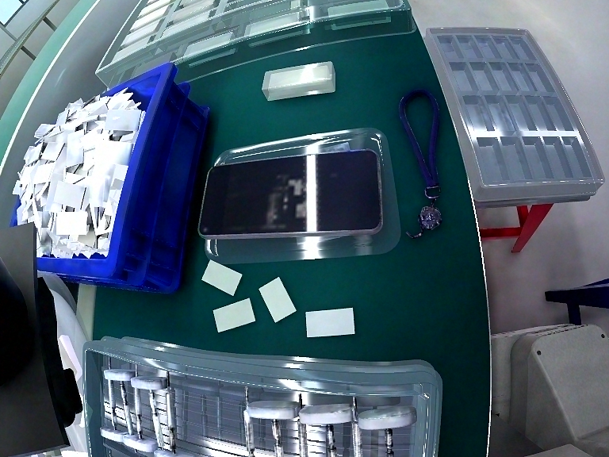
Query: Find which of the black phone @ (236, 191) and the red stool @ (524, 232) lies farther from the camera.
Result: red stool
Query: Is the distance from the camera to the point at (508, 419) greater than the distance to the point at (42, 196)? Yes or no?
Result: Yes.
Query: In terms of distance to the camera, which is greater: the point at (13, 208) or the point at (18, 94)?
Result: point at (18, 94)
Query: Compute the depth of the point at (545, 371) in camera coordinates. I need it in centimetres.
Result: 41.9
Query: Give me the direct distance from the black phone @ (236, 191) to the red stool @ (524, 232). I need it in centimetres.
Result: 80.5
